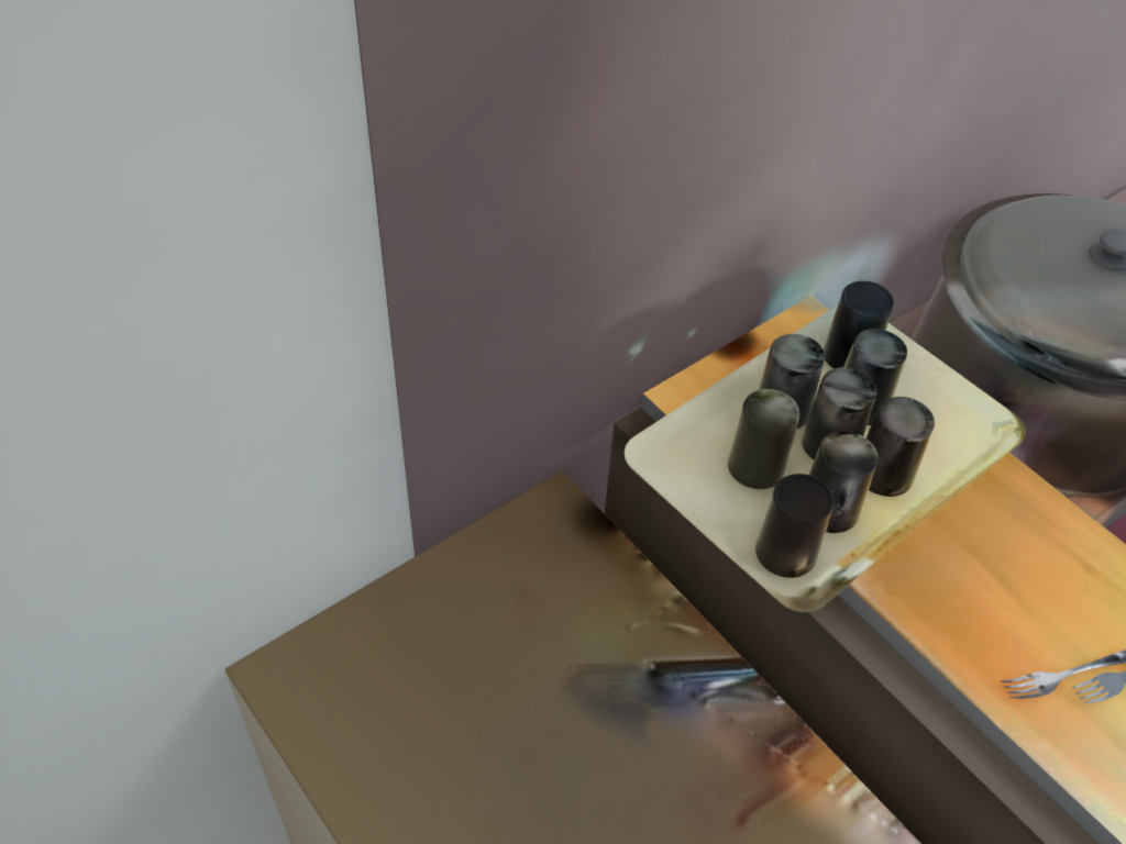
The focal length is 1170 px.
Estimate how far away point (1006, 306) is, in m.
1.533
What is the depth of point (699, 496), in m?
1.378
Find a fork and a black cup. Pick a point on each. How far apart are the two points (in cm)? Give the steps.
Fork: pixel (1049, 680), depth ≈ 124.0 cm
Black cup: pixel (792, 503), depth ≈ 124.8 cm
Gap across the image ≈ 32.9 cm
Depth gap = 124.8 − 124.0 = 0.8 cm
Straight-line distance = √(gap across the image² + depth gap²) = √(32.9² + 0.8²) = 32.9 cm
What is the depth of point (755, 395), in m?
1.347
